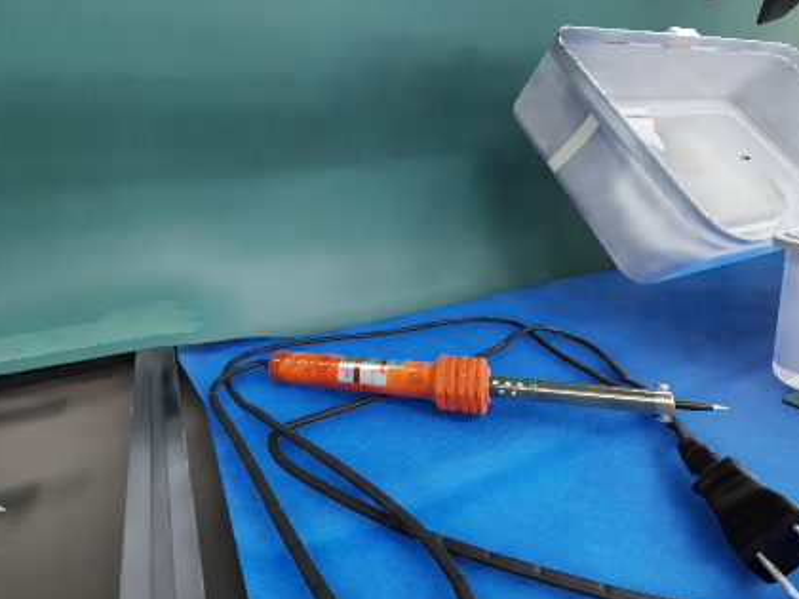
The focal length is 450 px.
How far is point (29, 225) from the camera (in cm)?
26.6
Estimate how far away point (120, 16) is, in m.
0.28
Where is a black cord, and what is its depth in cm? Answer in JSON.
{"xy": [742, 506], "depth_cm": 13.5}
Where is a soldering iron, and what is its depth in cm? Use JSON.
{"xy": [474, 390], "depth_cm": 20.1}
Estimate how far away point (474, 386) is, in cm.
20.1
